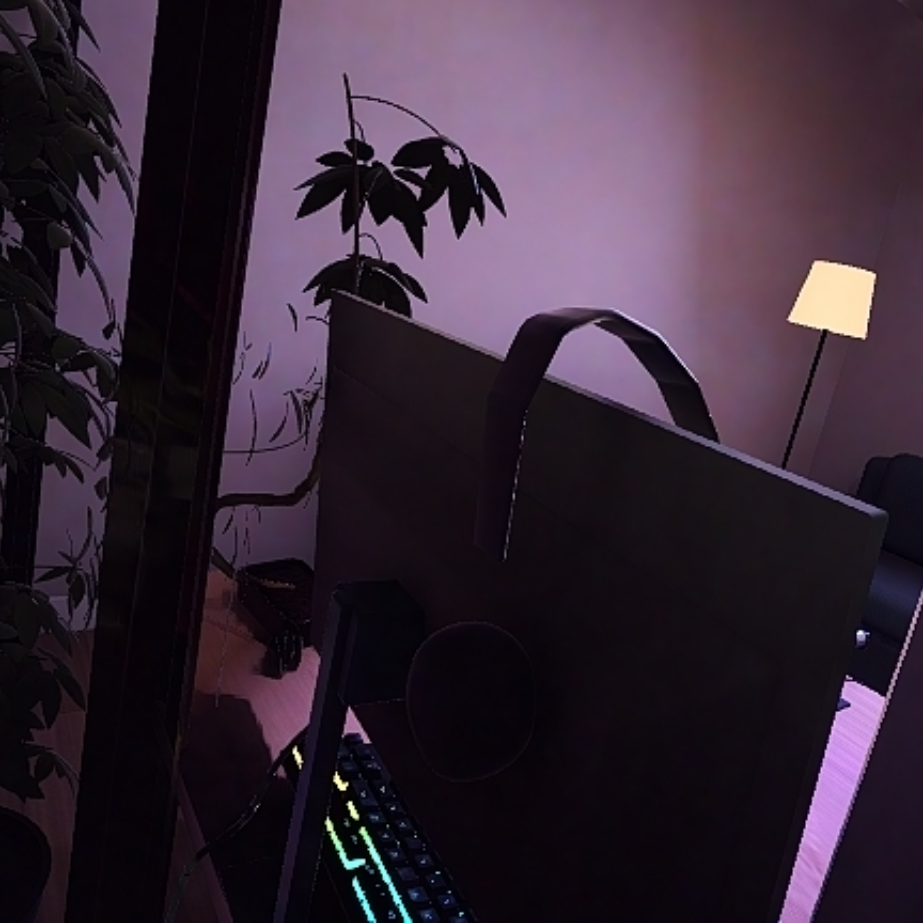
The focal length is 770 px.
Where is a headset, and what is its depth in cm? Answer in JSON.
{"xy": [464, 740], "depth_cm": 33.1}
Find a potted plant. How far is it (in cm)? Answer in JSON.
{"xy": [402, 199], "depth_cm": 87.1}
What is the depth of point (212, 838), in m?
0.593
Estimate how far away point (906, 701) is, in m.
0.237
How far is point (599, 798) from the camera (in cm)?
32.8
